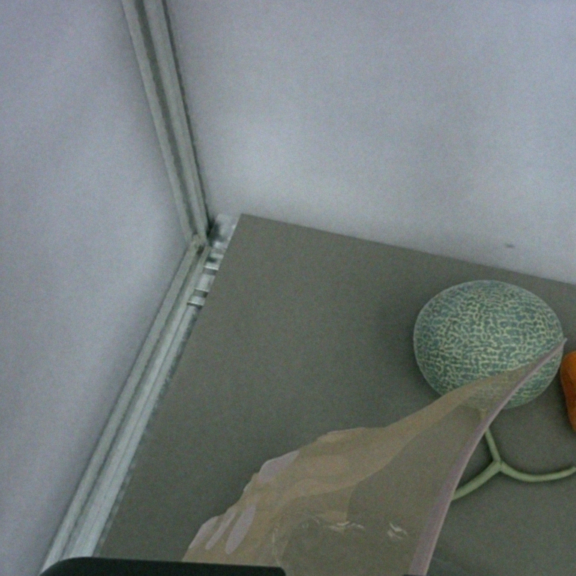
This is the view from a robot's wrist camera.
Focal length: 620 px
[request] Let me know the depth of the point at x=135, y=338. I need it in inches.
[reply] 26.5 in.
[request] What's nearer the camera in this picture, the point at x=540, y=553 or the point at x=563, y=221?
[reply] The point at x=540, y=553.
[request] what's the real distance the point at x=382, y=384 to the point at x=307, y=407
I need it in inches.
[reply] 3.0 in.
[request] Give me the range from the camera to the point at x=307, y=407. I need it in inches.
[reply] 23.3 in.
[request] Depth ordering question: the point at x=495, y=466 in front of the point at x=297, y=239 relative to the camera? Reply YES or NO.
[reply] YES.
[request] What's the depth to the point at x=382, y=384 (inches)?
[reply] 23.7 in.
